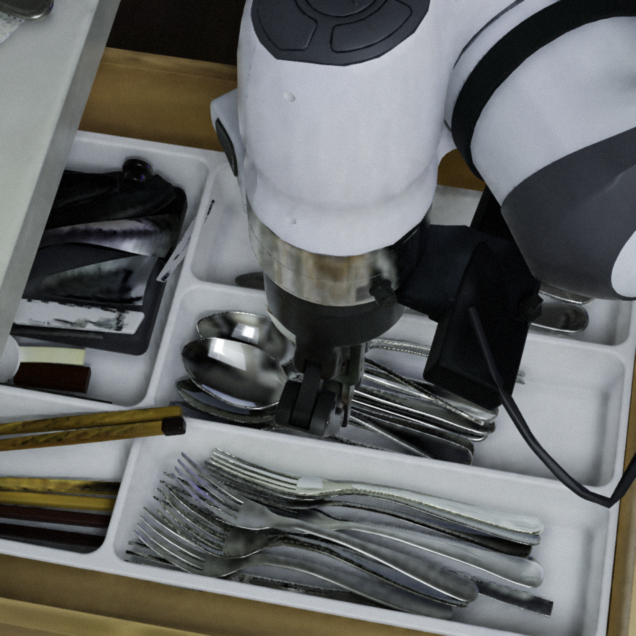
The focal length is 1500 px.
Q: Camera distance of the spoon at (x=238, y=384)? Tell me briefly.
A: Relative to the camera, the spoon at (x=238, y=384) sits at a depth of 90.4 centimetres.
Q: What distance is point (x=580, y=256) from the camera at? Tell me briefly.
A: The distance from the camera to point (x=580, y=256) is 59.0 centimetres.
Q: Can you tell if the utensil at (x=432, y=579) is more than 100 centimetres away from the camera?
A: nope
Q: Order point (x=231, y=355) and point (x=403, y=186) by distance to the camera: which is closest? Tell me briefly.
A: For point (x=231, y=355) versus point (x=403, y=186), closer to the camera is point (x=403, y=186).
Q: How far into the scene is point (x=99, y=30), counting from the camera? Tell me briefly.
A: The estimated depth of point (x=99, y=30) from the camera is 87.9 centimetres.
